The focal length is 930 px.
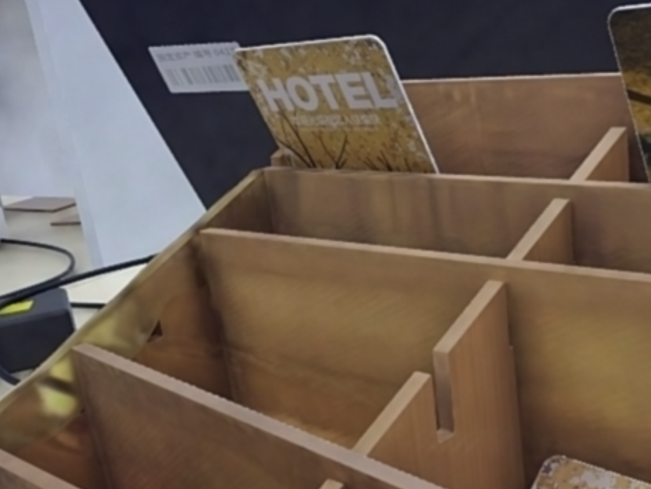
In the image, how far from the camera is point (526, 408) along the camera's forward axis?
0.181 m

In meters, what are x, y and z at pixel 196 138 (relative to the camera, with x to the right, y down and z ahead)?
(-0.067, -0.055, 0.516)

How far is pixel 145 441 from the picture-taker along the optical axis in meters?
0.211

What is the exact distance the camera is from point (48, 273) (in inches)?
28.15

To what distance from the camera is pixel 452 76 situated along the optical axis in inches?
15.12

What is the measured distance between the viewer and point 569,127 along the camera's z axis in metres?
0.216

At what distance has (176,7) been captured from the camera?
1.493ft

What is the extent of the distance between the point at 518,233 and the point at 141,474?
10.2 cm

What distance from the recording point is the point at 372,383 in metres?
0.215

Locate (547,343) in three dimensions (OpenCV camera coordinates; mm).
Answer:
(42, 19, 173)

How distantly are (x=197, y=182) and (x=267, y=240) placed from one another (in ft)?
1.055

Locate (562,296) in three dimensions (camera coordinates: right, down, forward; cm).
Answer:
(4.3, 1.0, 16.7)

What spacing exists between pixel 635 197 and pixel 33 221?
83.3 cm

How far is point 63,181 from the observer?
3.464 ft

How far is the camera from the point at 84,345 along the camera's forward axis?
23.0cm

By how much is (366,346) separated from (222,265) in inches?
2.05
